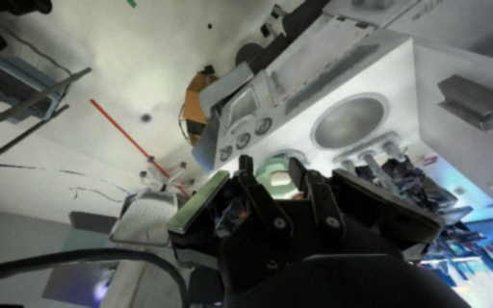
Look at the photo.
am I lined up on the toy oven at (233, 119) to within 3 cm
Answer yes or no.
no
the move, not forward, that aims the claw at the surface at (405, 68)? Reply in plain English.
That's 25.0 cm to the right and 11.4 cm up.
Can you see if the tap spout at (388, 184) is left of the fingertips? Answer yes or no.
no
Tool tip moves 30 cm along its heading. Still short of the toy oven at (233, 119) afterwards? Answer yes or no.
yes
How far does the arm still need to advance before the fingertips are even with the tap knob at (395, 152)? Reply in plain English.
It's 16.8 cm.
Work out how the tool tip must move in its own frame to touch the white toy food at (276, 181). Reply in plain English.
Measured from the fingertips in the gripper's frame, the white toy food at (276, 181) lies 5.5 cm to the right, 13.7 cm down and 17.6 cm forward.
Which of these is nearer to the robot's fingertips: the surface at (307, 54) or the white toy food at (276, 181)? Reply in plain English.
The answer is the white toy food at (276, 181).
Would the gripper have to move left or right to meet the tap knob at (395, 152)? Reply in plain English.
Right, I think.
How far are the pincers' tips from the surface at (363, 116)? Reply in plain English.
Something like 34.4 cm.
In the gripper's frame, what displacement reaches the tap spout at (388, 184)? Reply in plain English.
The hand-frame displacement from the fingertips to the tap spout at (388, 184) is 29.4 cm to the right, 11.5 cm down and 12.5 cm forward.
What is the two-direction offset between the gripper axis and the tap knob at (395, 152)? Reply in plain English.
To line the gripper up with the tap knob at (395, 152) in its own frame, it should move 32.7 cm to the right and 5.5 cm down.
